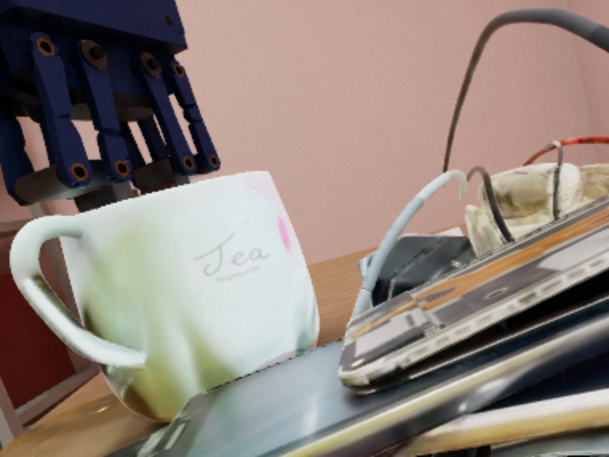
<question>Who's closer to the camera, the open phone @ <577, 234> or the mug @ <230, 245>?</question>
<answer>the open phone</answer>
<question>Is the separation between the dark grey phone @ <242, 421> and the camera under 200 mm? Return a boolean.</question>
<answer>true</answer>
<question>How far into the scene is the surface at <362, 353>, counting from the camera (mm)?</question>
<answer>around 105 mm</answer>
<question>How far would I have to move to get from the open phone @ <577, 234> to the dark grey phone @ <242, 421> in a straight line (mm)?</question>
<answer>around 103 mm</answer>
<question>distance from the mug @ <230, 245> to the surface at <63, 299> (mm)?</question>
<answer>around 1427 mm</answer>
<question>What is the distance between the camera and the surface at <502, 318> (mm)?</question>
<answer>around 90 mm</answer>
